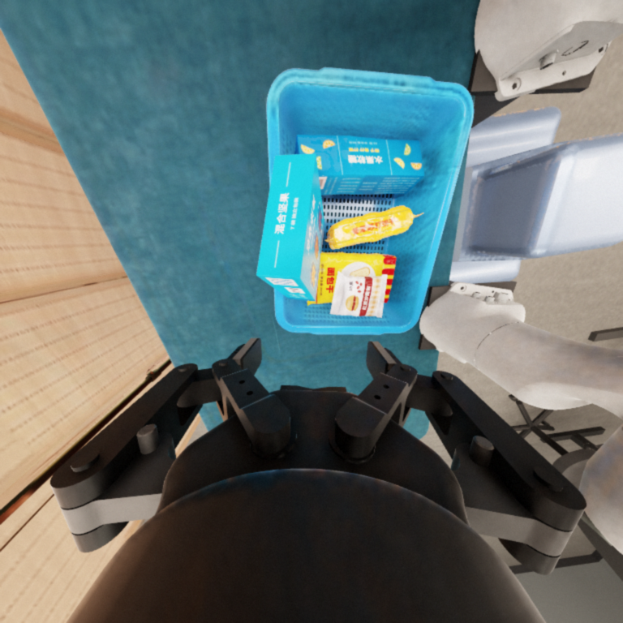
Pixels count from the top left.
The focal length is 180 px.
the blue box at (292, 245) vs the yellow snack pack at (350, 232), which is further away The more distant is the yellow snack pack.
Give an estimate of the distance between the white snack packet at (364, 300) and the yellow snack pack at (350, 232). It comes to 0.120 m.
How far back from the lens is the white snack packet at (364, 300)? 0.335 m.
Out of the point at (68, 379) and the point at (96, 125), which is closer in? That would be the point at (96, 125).
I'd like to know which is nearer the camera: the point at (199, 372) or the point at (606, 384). Closer: the point at (199, 372)
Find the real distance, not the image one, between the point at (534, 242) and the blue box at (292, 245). My estimate is 0.535 m.
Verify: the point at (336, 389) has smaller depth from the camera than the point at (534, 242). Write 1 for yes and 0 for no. 1
